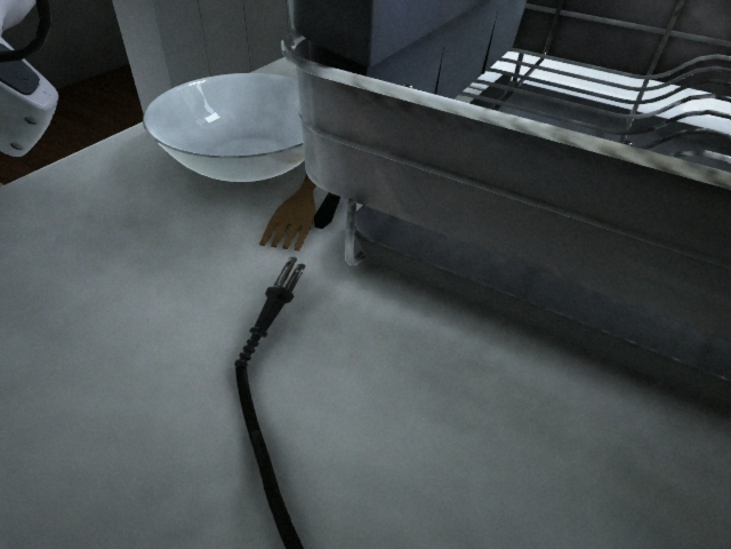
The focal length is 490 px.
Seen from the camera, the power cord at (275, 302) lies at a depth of 246 mm.
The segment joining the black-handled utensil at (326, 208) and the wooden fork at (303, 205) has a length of 17 mm.
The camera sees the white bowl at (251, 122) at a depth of 415 mm.
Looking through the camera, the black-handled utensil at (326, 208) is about 341 mm away.
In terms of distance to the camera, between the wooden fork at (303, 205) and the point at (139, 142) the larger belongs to the point at (139, 142).
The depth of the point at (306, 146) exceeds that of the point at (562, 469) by 54 mm.
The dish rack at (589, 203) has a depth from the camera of 196 mm.
